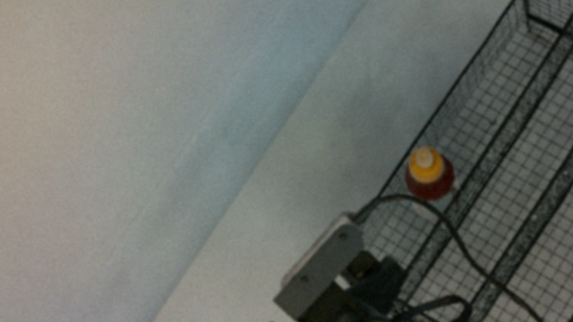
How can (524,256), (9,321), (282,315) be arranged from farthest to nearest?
(282,315) > (524,256) > (9,321)

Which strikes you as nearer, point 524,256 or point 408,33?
point 524,256

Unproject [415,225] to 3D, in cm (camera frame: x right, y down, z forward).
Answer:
(13.9, 7.0, 133.1)

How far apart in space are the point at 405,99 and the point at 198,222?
0.879ft

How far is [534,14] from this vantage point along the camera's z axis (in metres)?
1.373

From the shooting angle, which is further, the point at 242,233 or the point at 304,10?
the point at 242,233

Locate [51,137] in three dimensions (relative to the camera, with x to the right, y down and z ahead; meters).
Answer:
(-0.187, -0.019, 0.986)

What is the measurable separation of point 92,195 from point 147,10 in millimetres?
184

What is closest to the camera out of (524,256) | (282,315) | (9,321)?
(9,321)

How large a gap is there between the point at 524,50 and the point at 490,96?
66 millimetres

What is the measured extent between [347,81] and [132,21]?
1.450 ft

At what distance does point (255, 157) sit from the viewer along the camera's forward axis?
4.514 feet

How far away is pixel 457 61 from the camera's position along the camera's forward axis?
1.376 meters

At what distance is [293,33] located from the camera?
129.0 cm

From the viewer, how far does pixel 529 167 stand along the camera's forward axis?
1.323m

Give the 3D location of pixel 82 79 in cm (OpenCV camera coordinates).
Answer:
(-16.1, -6.4, 98.1)

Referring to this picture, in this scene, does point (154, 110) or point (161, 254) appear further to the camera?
point (161, 254)

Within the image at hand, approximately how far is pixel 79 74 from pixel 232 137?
34.0 cm

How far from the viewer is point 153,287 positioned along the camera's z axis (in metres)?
1.317

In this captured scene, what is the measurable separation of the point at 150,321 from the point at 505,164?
0.423 meters

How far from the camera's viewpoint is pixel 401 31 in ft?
4.596

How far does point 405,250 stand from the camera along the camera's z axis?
1.280 metres

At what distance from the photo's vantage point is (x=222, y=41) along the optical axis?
1159 millimetres
